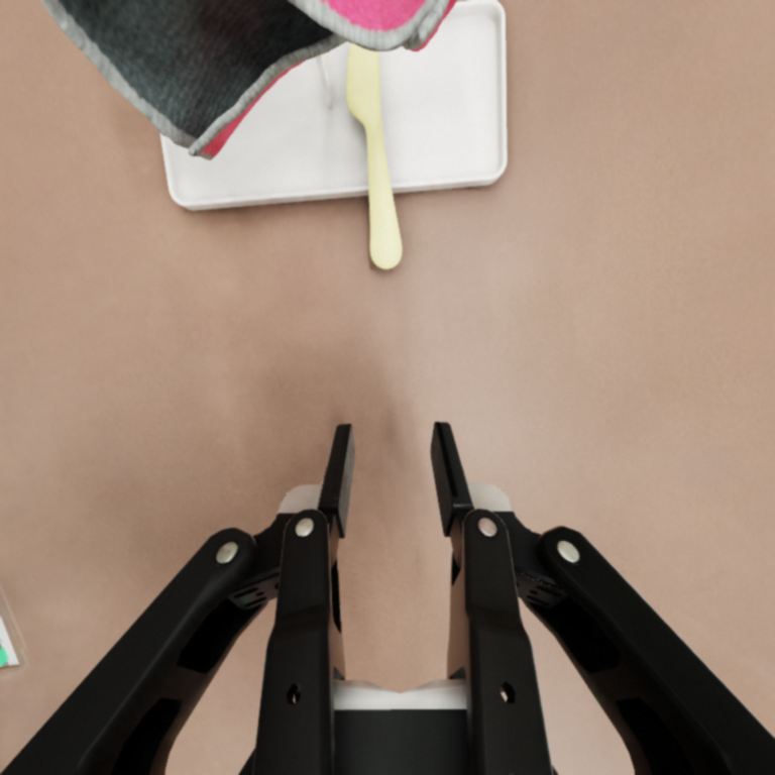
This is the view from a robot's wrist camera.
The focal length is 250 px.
1. How far in front of the tool tip does the pale yellow knife at (386, 257) sit along the gripper's axis, ignoring sideways offset? Give it in centimetres.
approximately 12 cm
2. The distance from the gripper fingertips to the point at (633, 240) is what? Give it in centimetres.
approximately 24 cm
3. gripper has to go left to reach the point at (774, 56)? Answer yes or no.
no
